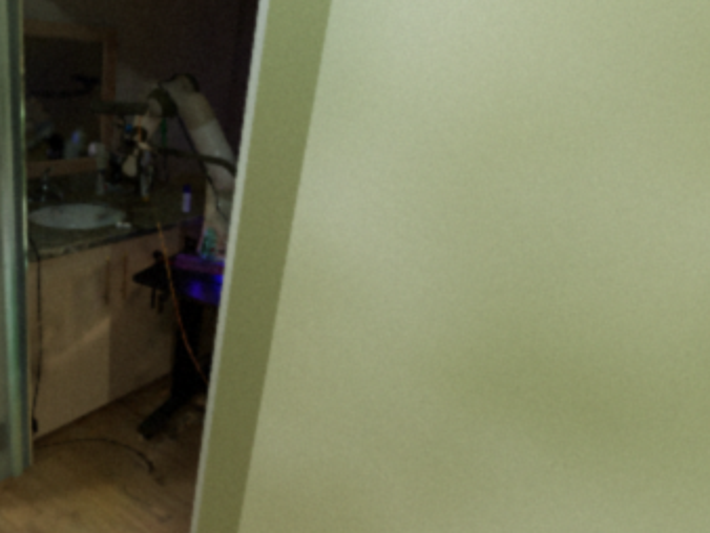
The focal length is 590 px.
What is the depth value of the spot at pixel (x=87, y=355), in meters? No need to be exact. About 2.2 meters
How distant is the spot at pixel (x=38, y=105) from the spot at pixel (x=160, y=196), in meters? No need to be exact. About 0.7 meters
Figure out whether the spot at pixel (x=185, y=93) or the spot at pixel (x=160, y=196) is nearer the camera. The spot at pixel (x=185, y=93)
From where this photo was taken, how far away is the spot at pixel (x=209, y=194), in meters? No need to be exact. About 2.2 meters
Tell me the distance between the spot at pixel (x=108, y=246) and the spot at pixel (x=209, y=194). In meters, please. No need to be exact. About 0.4 meters
